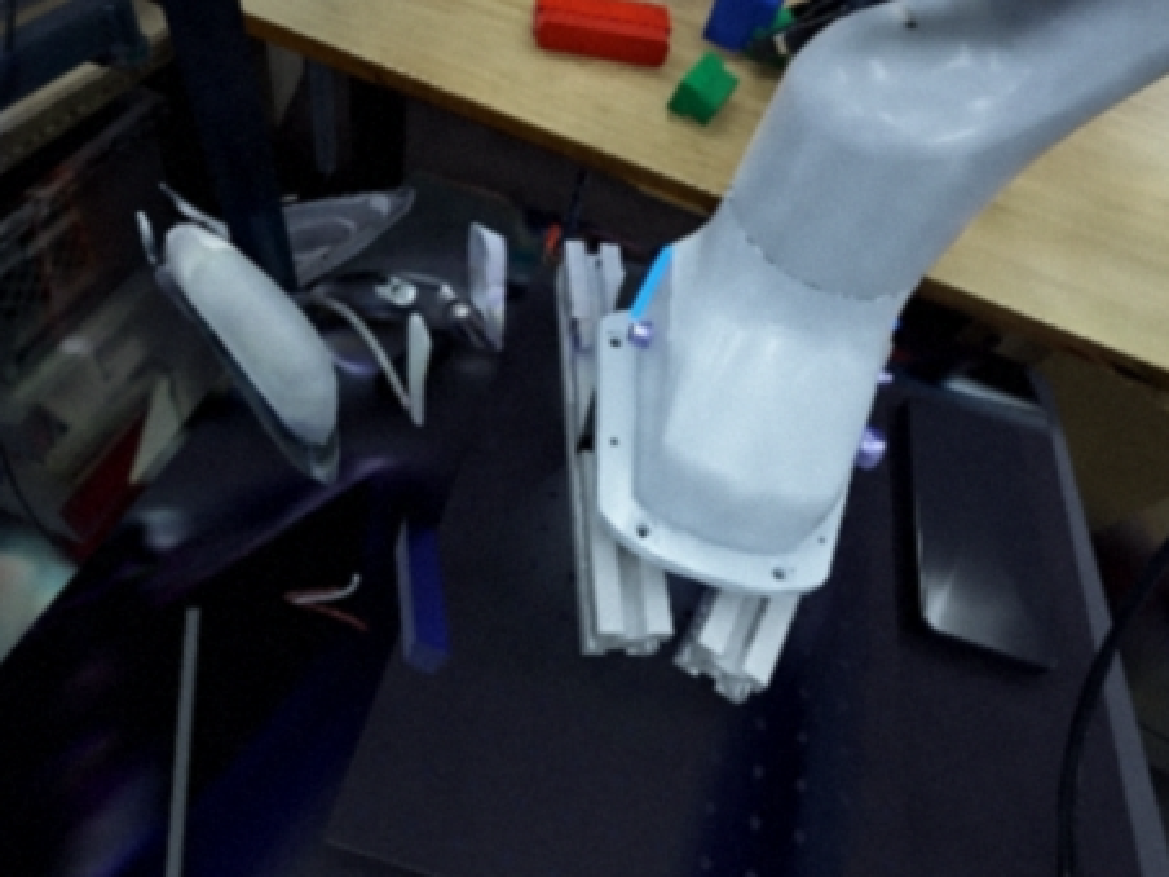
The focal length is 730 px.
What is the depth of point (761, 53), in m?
0.72
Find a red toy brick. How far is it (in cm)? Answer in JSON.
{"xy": [572, 32], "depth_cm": 66.4}
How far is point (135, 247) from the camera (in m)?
1.10
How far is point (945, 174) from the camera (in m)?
0.30
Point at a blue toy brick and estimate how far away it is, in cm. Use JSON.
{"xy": [740, 16], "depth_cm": 71.1}
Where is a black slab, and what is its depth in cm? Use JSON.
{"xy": [976, 523], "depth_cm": 53.5}
